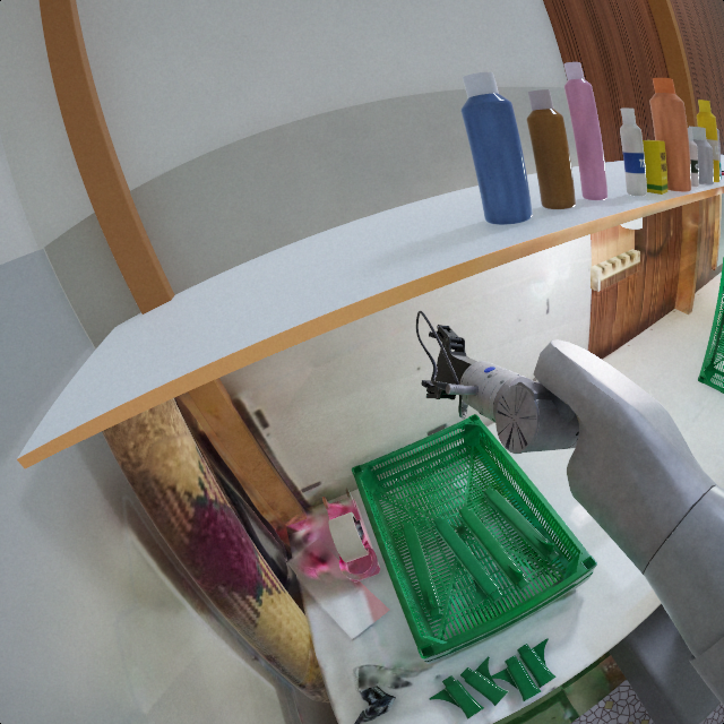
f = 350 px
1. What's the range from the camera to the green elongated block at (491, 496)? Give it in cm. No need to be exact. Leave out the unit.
57
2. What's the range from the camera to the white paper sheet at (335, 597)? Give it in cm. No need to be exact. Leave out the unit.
54
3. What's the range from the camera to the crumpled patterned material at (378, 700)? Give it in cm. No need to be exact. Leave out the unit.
35
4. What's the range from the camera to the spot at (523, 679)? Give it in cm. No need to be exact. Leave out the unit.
31
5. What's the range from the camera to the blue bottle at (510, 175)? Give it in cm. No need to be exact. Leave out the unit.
25
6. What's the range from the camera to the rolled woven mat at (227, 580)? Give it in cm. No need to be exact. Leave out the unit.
40
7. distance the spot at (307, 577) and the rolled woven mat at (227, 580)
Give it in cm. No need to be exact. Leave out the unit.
23
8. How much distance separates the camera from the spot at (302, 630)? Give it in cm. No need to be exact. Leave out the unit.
47
